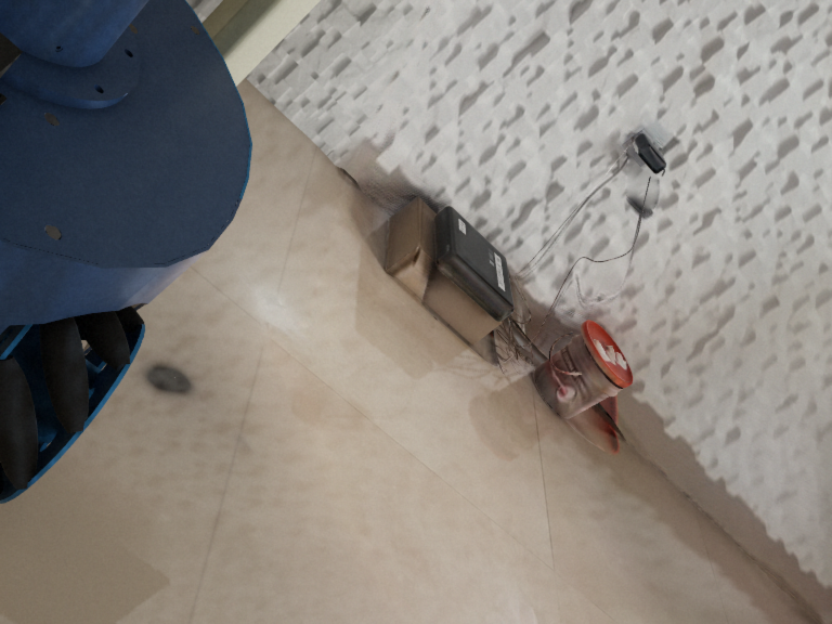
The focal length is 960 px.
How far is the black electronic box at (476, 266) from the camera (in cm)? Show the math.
Actual span: about 20.1 cm
Endpoints: (434, 227), (513, 302)
Span in pixels = sqrt((513 - 434)^2 + (302 - 227)^2) = 109 px
Depth = focal length * actual span / span in pixels = 960 * 20.1 / 109 = 177.0 cm
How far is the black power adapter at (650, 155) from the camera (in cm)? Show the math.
Actual span: about 7.7 cm
Endpoints: (635, 137), (662, 169)
Span in pixels = sqrt((662 - 635)^2 + (169 - 137)^2) = 42 px
Depth = focal length * actual span / span in pixels = 960 * 7.7 / 42 = 176.0 cm
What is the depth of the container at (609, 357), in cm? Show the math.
Actual span: about 15.4 cm
Endpoints: (585, 321), (628, 385)
Span in pixels = sqrt((628 - 585)^2 + (385 - 321)^2) = 77 px
Depth = focal length * actual span / span in pixels = 960 * 15.4 / 77 = 192.0 cm
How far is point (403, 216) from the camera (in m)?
1.83
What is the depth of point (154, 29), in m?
0.93
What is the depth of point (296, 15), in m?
1.13
